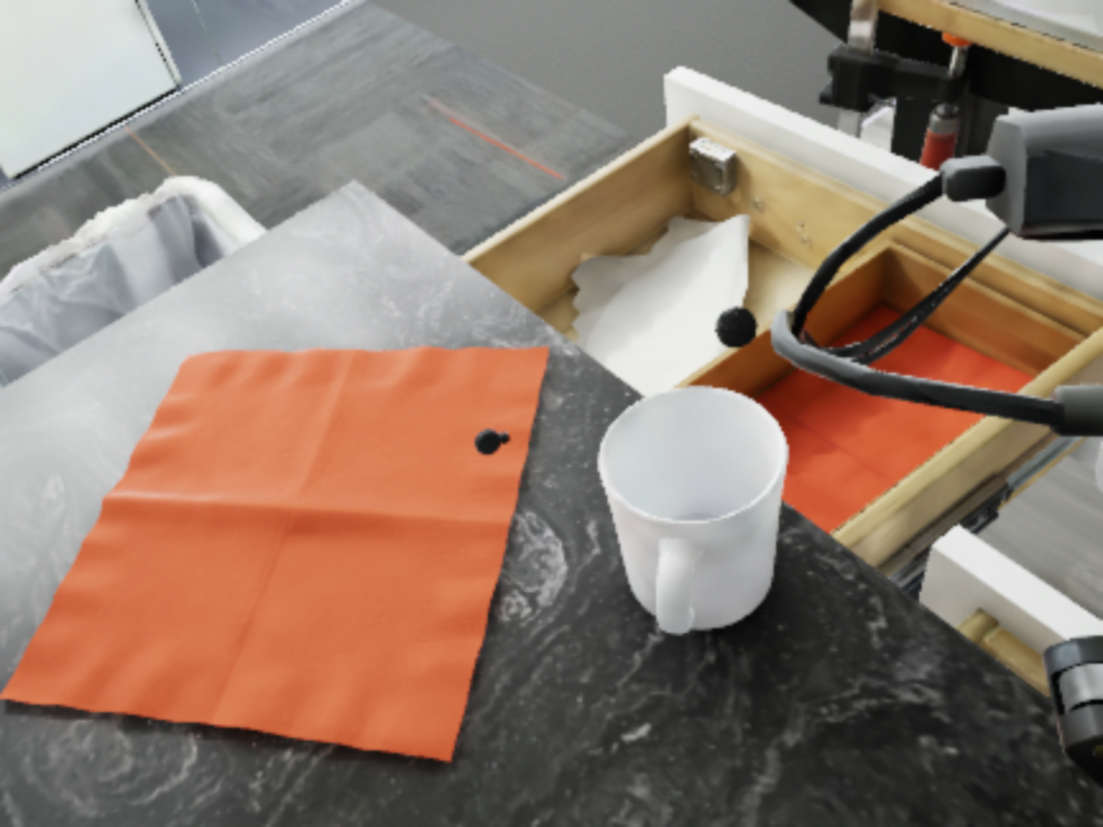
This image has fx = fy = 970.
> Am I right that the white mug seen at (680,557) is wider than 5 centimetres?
Yes
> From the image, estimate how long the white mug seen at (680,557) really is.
10.4 centimetres
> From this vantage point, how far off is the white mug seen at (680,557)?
36.4 centimetres
